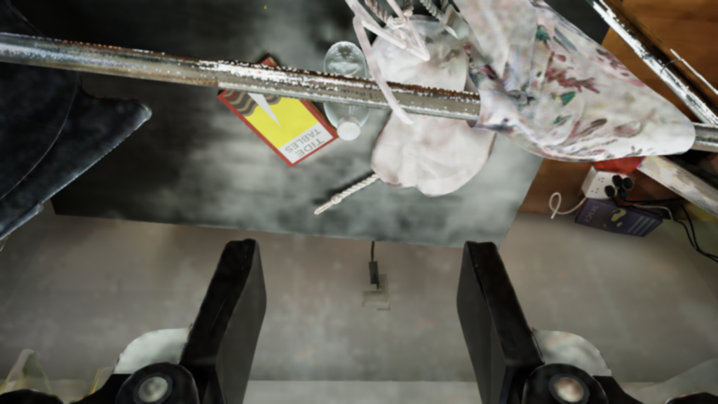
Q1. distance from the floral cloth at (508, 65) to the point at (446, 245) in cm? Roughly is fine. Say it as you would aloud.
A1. seventy-four centimetres

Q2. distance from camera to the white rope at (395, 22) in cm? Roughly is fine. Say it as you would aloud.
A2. fifty-eight centimetres

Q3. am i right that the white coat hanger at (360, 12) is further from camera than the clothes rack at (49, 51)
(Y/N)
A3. Y

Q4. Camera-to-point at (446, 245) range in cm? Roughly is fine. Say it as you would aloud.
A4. one hundred seven centimetres

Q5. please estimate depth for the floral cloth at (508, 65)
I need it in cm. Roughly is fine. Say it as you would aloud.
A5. thirty-six centimetres

